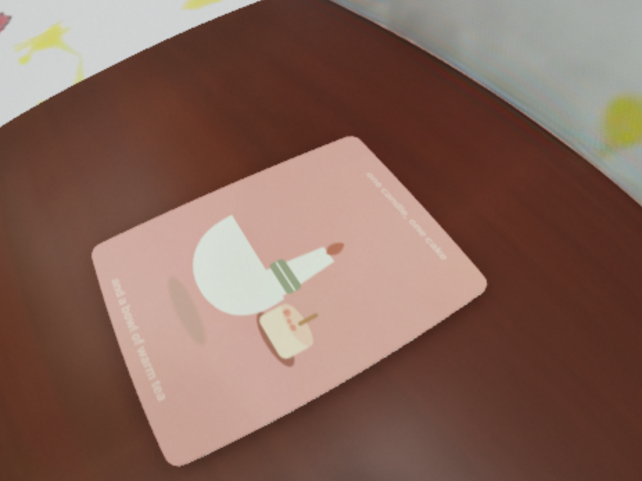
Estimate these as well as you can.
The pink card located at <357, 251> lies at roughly 7 inches from the camera.
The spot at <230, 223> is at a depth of 7 inches.
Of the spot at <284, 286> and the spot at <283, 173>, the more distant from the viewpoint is the spot at <283, 173>.
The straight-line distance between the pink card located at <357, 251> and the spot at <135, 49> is 7 inches.
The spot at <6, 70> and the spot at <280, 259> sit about 8 inches from each other.
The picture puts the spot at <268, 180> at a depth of 7 inches.
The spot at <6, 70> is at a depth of 8 inches.
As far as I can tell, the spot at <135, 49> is 8 inches from the camera.
